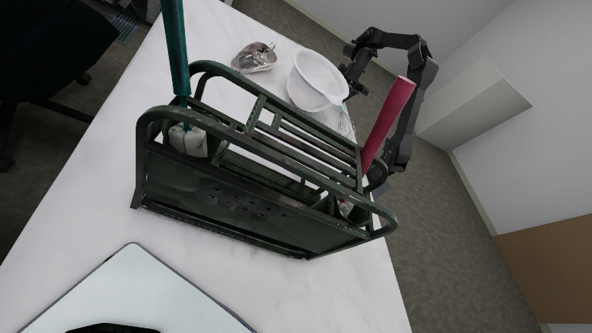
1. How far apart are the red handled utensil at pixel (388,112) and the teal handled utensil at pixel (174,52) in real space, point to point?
24.3cm.
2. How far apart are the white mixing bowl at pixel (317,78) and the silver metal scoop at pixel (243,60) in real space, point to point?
26.2cm.
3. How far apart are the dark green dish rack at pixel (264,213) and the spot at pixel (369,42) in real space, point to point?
74.4cm.
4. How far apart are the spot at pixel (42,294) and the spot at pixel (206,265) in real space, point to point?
18.8cm.
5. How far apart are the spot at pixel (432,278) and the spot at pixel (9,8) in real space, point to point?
266.8cm.
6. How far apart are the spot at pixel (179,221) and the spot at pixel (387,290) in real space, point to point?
51.0cm.
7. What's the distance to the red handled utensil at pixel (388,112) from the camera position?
25.9cm.
